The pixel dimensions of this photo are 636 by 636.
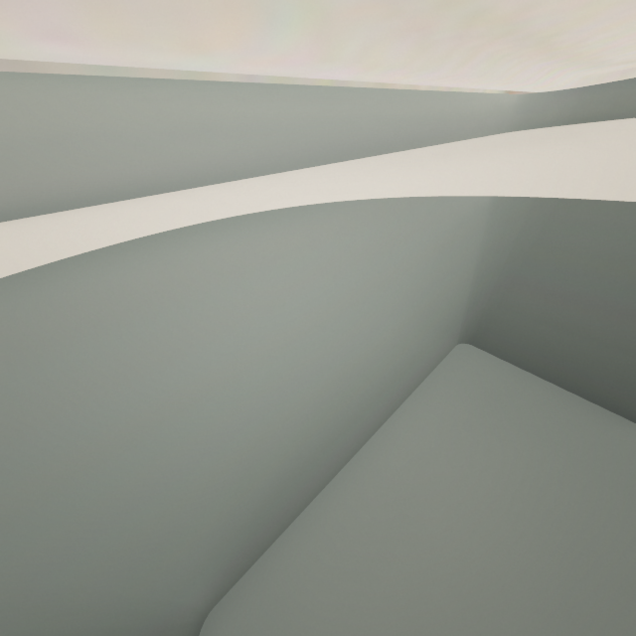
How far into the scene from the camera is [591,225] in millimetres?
102

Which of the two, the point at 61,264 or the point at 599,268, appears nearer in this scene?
the point at 61,264

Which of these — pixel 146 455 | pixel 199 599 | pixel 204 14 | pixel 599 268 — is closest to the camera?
pixel 204 14

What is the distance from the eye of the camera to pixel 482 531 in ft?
0.289

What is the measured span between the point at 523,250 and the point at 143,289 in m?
0.180

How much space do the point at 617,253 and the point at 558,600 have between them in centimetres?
14.6

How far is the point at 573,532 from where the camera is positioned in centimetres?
8.5

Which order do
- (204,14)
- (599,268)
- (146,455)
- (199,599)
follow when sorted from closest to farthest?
(204,14) < (146,455) < (199,599) < (599,268)

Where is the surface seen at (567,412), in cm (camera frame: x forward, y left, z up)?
(12.0, -14.6, -5.5)

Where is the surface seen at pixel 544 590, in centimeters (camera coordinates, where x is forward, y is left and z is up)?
(7.5, -8.3, -10.0)

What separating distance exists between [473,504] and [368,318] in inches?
3.99

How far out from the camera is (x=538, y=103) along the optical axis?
0.094 metres

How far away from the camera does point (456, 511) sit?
93mm

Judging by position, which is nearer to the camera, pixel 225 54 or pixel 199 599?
pixel 225 54

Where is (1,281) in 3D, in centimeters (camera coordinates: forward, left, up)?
(2.7, 4.1, 0.5)

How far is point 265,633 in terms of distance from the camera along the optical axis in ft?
0.244

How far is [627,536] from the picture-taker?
0.083 meters

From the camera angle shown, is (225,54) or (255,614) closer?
(225,54)

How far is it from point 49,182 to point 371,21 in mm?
44

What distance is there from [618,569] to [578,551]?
11 millimetres

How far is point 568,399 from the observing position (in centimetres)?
12.5

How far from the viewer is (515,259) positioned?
12.7 cm

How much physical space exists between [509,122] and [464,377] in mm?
141
